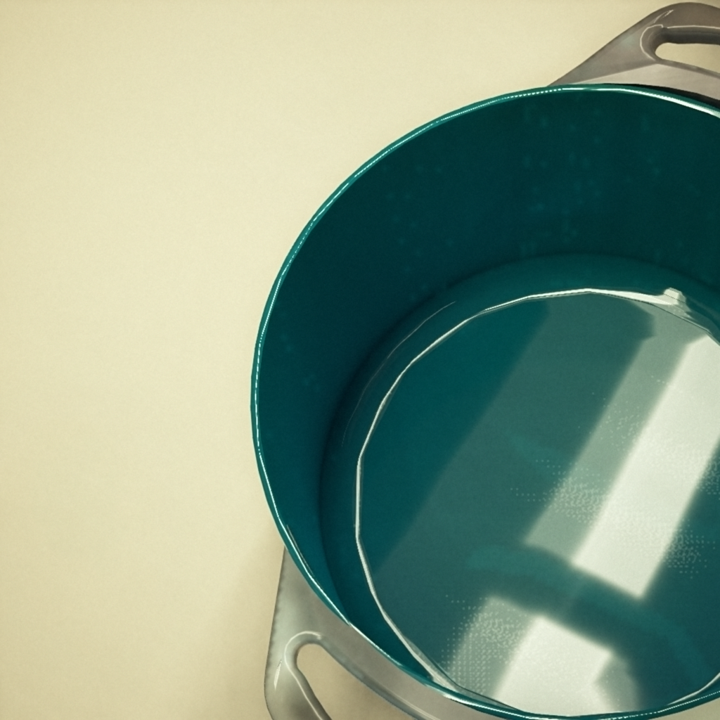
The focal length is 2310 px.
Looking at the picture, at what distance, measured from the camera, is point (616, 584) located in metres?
0.458

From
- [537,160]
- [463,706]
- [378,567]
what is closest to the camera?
[463,706]

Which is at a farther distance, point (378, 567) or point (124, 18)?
point (124, 18)

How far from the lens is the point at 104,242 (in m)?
0.492

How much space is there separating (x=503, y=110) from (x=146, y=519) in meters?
0.122

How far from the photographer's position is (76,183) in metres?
0.497

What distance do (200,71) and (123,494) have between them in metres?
0.095

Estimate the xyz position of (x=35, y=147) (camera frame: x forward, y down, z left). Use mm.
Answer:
(500, -46, 70)

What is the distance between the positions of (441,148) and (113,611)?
0.122m

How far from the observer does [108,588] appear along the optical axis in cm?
46.9

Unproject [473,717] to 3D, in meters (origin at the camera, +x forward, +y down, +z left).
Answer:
(0.374, 0.058, -0.018)

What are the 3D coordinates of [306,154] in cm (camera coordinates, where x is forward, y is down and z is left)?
(49.4, -4.4, 1.1)

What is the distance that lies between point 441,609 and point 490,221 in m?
0.078

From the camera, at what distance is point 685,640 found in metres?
0.454

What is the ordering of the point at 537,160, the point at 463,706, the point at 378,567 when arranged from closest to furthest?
the point at 463,706, the point at 537,160, the point at 378,567

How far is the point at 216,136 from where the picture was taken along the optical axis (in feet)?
1.631

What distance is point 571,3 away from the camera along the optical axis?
500mm

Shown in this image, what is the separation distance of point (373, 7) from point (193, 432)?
0.336 ft

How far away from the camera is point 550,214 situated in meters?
0.457

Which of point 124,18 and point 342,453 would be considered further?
point 124,18

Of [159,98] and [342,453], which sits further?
[159,98]

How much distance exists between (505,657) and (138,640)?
0.074 metres

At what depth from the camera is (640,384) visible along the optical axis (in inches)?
18.50
